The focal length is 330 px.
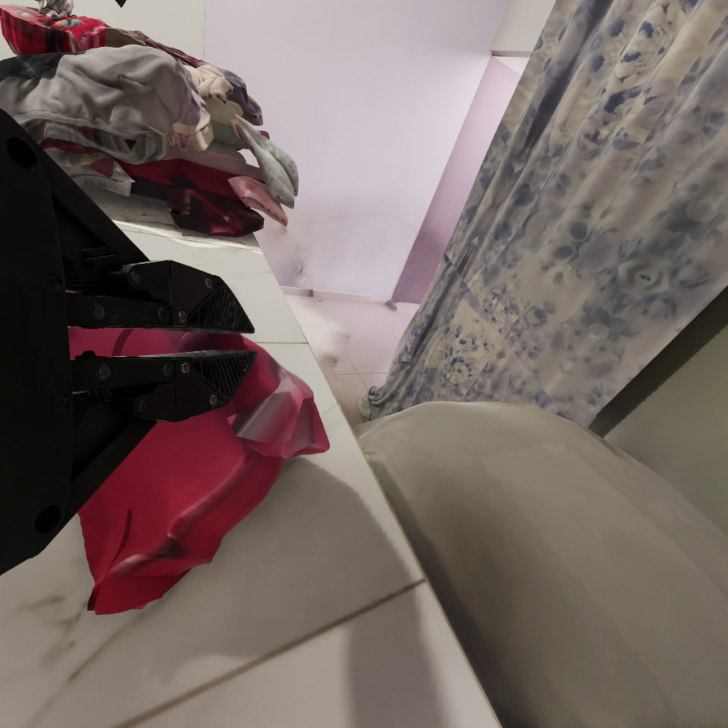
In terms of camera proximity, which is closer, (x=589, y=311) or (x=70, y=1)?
(x=70, y=1)

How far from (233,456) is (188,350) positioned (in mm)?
67

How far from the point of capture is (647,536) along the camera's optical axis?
511mm

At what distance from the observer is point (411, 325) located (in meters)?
1.774

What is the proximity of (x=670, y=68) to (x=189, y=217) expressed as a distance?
1267mm

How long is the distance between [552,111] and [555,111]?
0.241 feet

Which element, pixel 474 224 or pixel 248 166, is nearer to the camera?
pixel 248 166

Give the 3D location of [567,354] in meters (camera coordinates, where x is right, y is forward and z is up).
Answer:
(0.686, 1.115, 0.032)

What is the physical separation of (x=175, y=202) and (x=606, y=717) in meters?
0.966

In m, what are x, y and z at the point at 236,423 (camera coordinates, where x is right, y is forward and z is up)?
(-0.074, 0.191, -0.034)

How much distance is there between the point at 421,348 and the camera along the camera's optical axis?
67.01 inches

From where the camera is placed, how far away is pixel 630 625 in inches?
14.74

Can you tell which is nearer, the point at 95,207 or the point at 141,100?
the point at 95,207

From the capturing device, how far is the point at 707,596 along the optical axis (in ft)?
1.512

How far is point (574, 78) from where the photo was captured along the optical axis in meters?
1.064

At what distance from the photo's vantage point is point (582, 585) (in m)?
0.398

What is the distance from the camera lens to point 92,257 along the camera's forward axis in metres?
0.099

